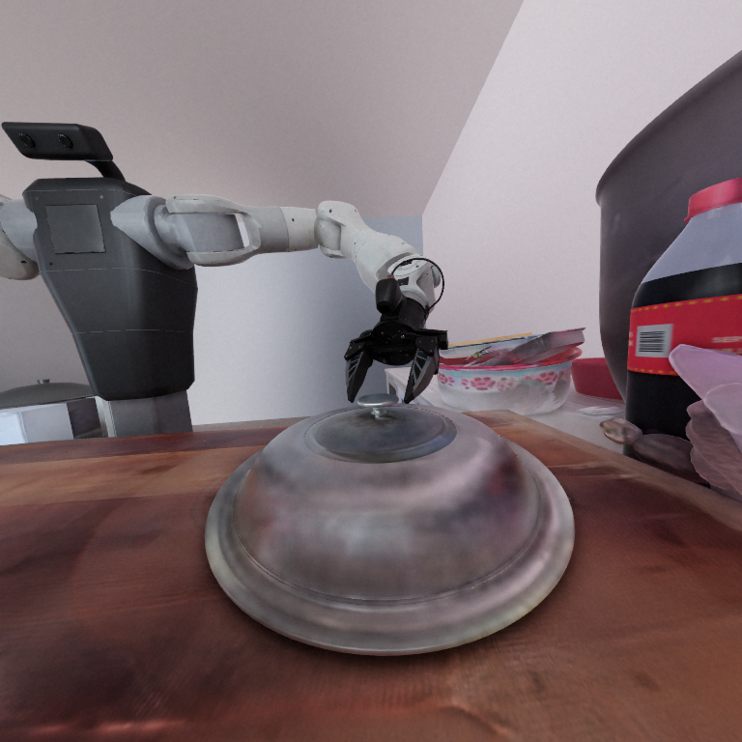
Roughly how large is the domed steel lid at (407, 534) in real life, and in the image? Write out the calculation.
True size ≈ 28.8 cm
Edge pixels: (222, 485), (562, 576)
Size in pixels = √((562 − 222)² + (576 − 485)²) = 352 px
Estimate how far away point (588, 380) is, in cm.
70.1
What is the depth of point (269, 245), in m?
0.50
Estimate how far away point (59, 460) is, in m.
0.34
